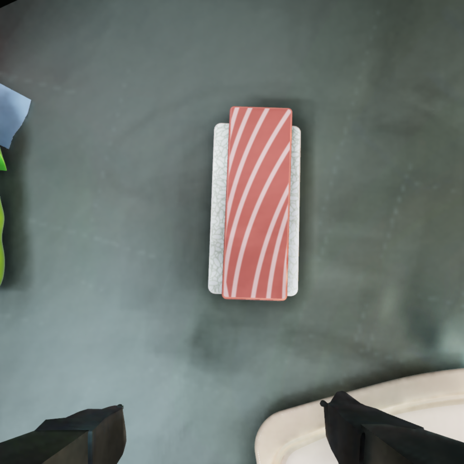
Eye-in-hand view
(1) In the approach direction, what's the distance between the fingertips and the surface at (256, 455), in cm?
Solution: 3.2cm
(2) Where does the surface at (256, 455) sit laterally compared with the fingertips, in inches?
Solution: 0.5in right
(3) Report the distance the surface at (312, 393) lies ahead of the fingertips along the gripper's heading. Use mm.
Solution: 49mm
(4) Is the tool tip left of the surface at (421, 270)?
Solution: yes
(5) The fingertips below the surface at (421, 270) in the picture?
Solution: yes
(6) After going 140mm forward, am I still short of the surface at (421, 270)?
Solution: no
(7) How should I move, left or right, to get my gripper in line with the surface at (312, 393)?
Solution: right
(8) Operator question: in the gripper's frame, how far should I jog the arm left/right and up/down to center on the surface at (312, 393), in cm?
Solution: 3.8cm right and 2.5cm down
